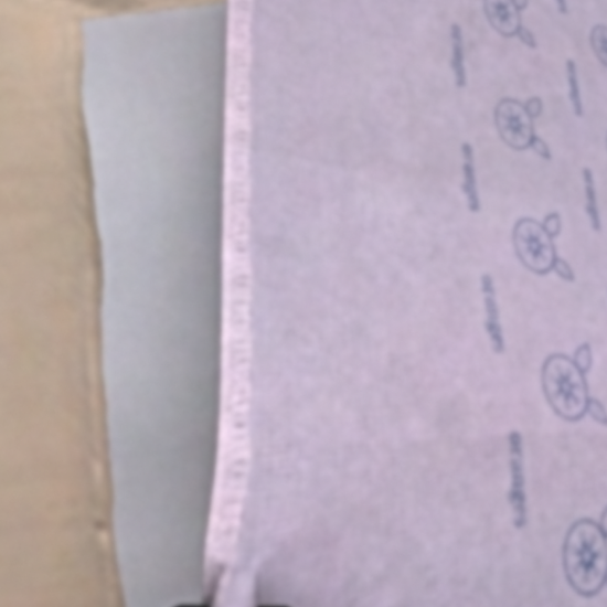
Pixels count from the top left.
Judging by depth only, is the spot at x=158, y=85 nearer to the viewer than the spot at x=478, y=445? -> no
quick q: the spot at x=174, y=581 under 13 in from the cam? -> yes
Find the distance between the spot at x=439, y=529 and the camera. Measure in inches. -> The photo places the spot at x=439, y=529 at a depth of 5.3 in.
nearer the camera? the spot at x=423, y=245 or the spot at x=66, y=585 -> Between the spot at x=423, y=245 and the spot at x=66, y=585, the lens is nearest to the spot at x=423, y=245.
Let me know the depth of the spot at x=524, y=34. Measure in inches. -> Looking through the camera, the spot at x=524, y=34 is about 8.0 in away.
Distance from the spot at x=478, y=445 to the spot at x=439, y=529 (inches)? -> The straight-line distance between the spot at x=439, y=529 and the spot at x=478, y=445 is 1.0 in.
Estimate, in the real 3D scene, the distance from the spot at x=524, y=34 to the spot at x=158, y=85. Measure in inches. -> A straight line from the spot at x=524, y=34 to the spot at x=158, y=85 would be 6.8 in long.
From the spot at x=423, y=245, how far is the spot at x=174, y=581 (inches)? -> In the real scene, the spot at x=423, y=245 and the spot at x=174, y=581 are separated by 6.7 in, point to point.
